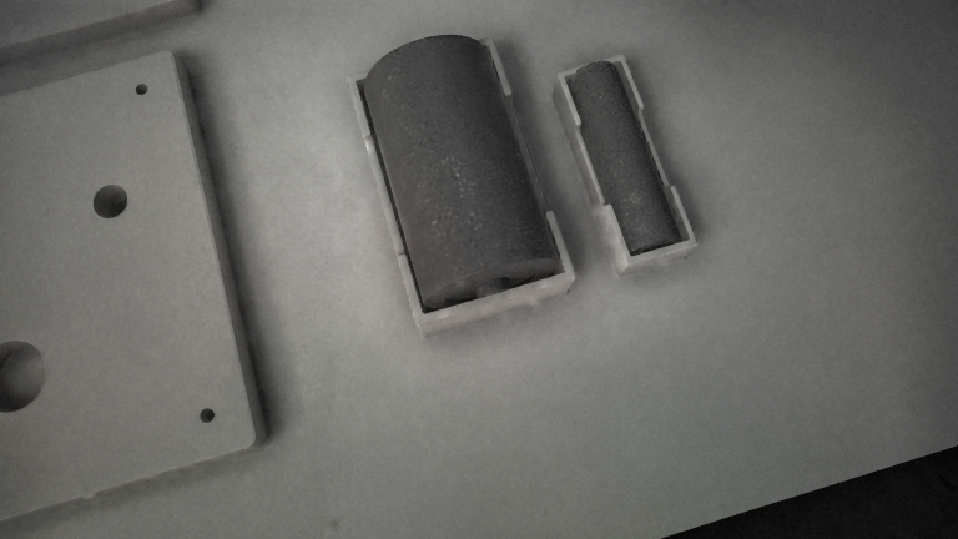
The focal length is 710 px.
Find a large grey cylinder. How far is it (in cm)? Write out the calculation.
Position in the image: (460, 256)
Opposite edges: (413, 41), (495, 294)
Apparent size = sqrt((495 - 413)**2 + (294 - 41)**2) = 266 px
True size ~ 6.1 cm
Distance = focal length * true size / apparent size = 710 * 6.1 / 266 = 16.3 cm
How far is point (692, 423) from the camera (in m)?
0.175
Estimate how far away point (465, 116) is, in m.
0.160
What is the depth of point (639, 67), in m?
0.197
